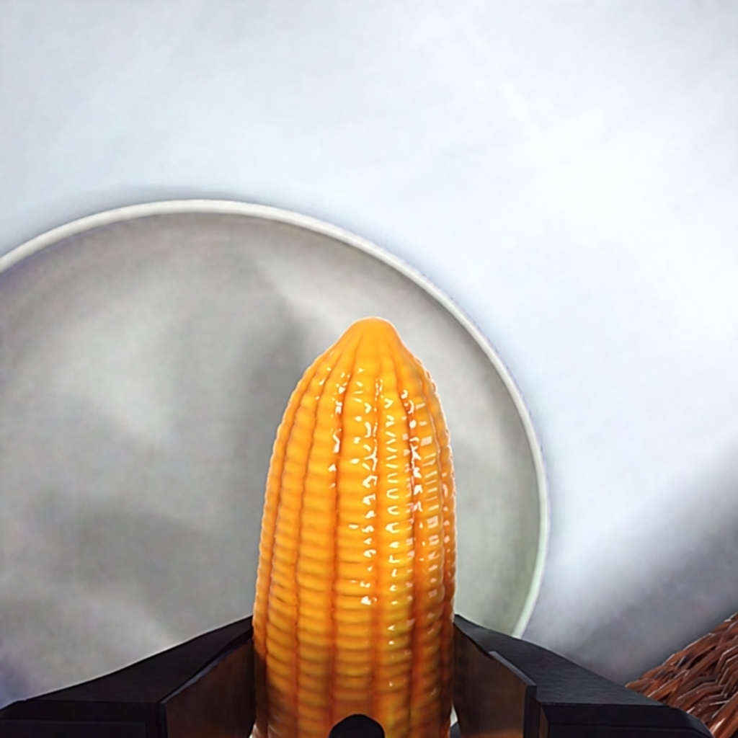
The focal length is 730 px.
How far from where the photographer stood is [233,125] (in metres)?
0.206

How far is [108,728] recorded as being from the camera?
110 mm

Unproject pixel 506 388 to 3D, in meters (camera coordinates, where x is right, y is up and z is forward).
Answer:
(0.038, -0.006, 0.203)

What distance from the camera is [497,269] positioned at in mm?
220

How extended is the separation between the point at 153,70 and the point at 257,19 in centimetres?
3.2

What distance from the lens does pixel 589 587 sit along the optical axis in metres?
0.253

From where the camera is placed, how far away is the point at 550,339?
227 millimetres

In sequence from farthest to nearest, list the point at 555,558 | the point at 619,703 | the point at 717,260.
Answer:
the point at 555,558 > the point at 717,260 > the point at 619,703

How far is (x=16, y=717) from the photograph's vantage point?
0.110 metres

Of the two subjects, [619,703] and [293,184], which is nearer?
[619,703]

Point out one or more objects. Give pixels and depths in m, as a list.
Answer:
- orange yellow corn [363, 653]: 0.148 m

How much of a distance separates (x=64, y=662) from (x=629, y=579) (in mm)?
194

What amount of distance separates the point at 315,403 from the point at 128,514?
0.118 metres

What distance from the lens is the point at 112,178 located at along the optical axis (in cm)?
20.8

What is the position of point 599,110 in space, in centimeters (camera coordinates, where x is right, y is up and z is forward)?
(6.6, 7.4, 20.9)

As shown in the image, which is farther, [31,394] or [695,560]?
[695,560]

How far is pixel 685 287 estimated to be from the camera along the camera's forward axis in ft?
0.736

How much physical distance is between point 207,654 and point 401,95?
15.2 cm
